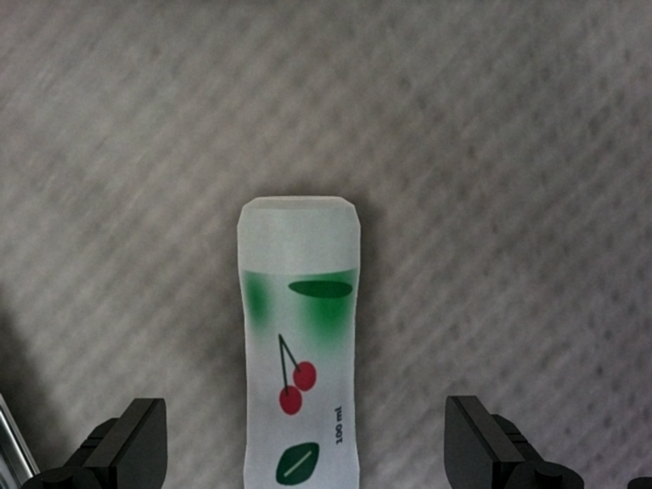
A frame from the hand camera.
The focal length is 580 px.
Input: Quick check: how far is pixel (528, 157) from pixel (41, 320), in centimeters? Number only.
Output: 17.0
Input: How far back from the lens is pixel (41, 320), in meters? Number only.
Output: 0.191
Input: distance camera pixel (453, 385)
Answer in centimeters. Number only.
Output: 19.8
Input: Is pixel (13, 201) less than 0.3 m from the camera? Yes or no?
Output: Yes
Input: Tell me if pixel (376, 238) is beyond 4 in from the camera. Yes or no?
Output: Yes
